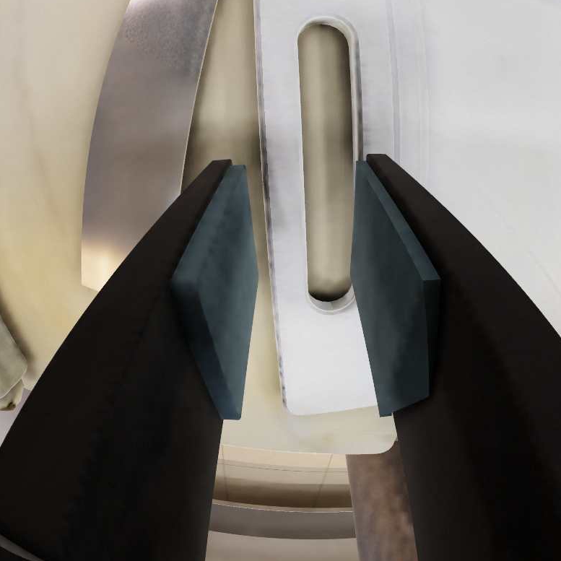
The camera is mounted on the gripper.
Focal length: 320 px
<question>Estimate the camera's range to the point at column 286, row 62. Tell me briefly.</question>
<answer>Around 7.4cm.</answer>
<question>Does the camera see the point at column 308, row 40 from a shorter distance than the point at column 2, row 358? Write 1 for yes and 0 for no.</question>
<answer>1</answer>
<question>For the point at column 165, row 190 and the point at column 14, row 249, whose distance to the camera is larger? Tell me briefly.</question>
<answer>The point at column 14, row 249 is further.</answer>
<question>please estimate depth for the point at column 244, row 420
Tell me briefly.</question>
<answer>Looks like 15.1cm.</answer>
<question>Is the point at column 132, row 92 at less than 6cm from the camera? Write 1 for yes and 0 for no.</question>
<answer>0</answer>
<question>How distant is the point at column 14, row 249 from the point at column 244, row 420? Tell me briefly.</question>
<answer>Around 14.2cm, point to point.</answer>
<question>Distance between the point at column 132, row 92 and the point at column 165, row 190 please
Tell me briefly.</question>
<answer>Just about 3.6cm.</answer>
